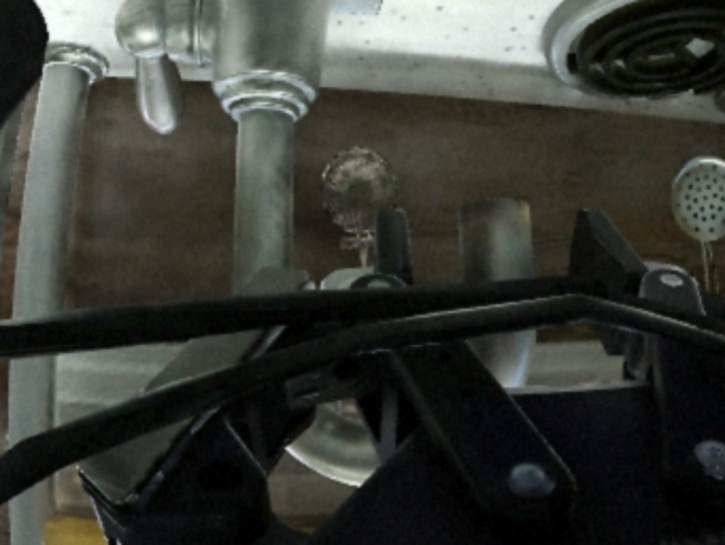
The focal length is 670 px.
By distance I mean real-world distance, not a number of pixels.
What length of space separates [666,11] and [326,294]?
25.4 cm

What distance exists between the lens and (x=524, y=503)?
0.074 metres

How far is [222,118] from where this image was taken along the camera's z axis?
36.0 cm

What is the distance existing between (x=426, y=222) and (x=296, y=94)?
16.6 cm

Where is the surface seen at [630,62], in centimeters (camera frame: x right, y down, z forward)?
(13.2, -10.0, 30.0)

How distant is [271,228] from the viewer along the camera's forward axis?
0.212 m

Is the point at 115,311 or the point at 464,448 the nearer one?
the point at 115,311

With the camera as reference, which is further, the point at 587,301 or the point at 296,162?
the point at 296,162

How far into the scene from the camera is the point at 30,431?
28.7 cm

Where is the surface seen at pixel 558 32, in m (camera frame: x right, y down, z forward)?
(0.091, -0.110, 0.290)

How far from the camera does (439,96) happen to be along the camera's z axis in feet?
1.259

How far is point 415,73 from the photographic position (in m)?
0.355

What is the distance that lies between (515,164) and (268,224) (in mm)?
215

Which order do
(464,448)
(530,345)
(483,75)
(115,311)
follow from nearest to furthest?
1. (115,311)
2. (464,448)
3. (530,345)
4. (483,75)

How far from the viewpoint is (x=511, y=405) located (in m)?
0.090

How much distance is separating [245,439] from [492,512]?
4.7 cm

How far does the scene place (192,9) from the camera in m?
0.213
